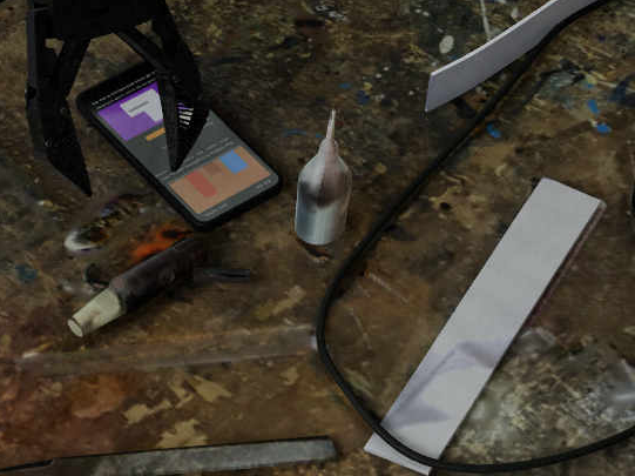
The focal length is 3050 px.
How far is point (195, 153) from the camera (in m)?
2.306
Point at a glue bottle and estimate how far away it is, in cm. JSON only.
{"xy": [317, 182], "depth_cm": 221.6}
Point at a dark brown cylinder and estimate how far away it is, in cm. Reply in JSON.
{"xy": [134, 287], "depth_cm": 219.3}
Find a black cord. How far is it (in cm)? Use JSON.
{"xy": [335, 371], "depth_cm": 216.3}
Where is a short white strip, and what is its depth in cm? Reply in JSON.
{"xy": [445, 366], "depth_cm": 217.5}
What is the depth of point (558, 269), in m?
2.242
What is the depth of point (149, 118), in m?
2.331
